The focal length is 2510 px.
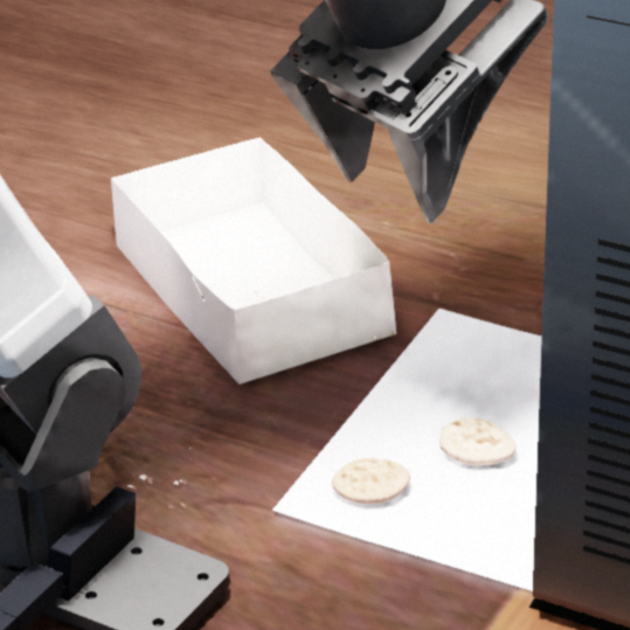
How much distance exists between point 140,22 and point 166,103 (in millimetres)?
124

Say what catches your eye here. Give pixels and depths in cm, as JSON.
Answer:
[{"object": "white box", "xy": [175, 227], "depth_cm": 154.8}, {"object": "round cookie", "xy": [354, 486], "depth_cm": 131.2}]

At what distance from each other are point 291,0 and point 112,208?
12.17 inches

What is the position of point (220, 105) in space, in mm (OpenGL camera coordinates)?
(-64, 141, -1682)

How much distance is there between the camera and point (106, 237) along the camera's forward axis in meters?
1.54

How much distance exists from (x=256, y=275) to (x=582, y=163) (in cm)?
44.0

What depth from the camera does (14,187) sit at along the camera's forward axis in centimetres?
159.7

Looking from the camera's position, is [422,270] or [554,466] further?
[422,270]

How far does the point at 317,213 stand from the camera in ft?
4.91

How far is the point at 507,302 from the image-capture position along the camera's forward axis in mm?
1475

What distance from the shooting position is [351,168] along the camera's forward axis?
4.333 ft

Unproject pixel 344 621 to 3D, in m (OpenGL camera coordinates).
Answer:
(0.014, -0.151, -1.239)

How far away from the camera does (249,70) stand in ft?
5.65

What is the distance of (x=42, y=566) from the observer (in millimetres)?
1227

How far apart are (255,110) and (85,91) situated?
121 millimetres

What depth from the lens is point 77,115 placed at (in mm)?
1675
